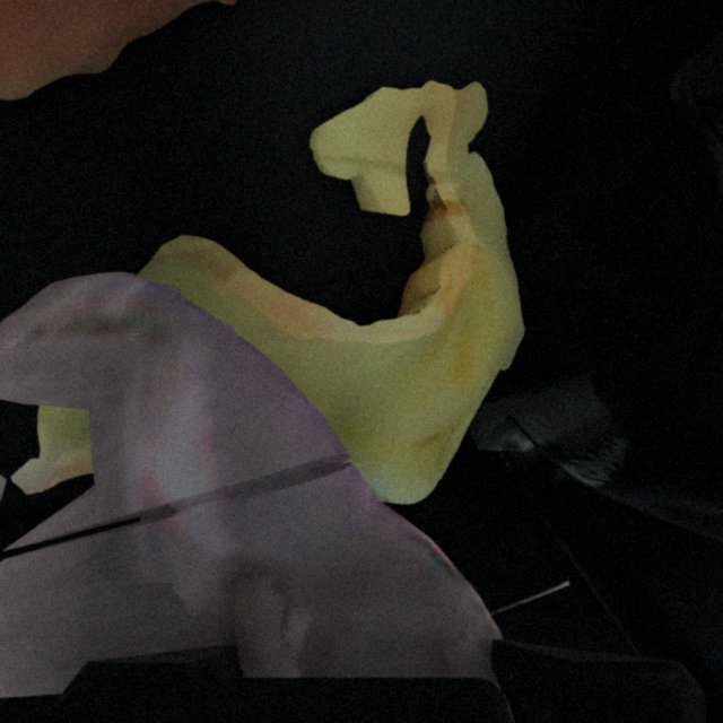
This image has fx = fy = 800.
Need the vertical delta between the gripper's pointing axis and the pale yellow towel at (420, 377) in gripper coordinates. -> up: 4.9 centimetres
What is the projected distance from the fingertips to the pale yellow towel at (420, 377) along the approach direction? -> ~22.0 centimetres
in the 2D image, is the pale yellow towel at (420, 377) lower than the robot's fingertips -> no
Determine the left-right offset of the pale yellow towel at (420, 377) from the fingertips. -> right: 2.7 centimetres
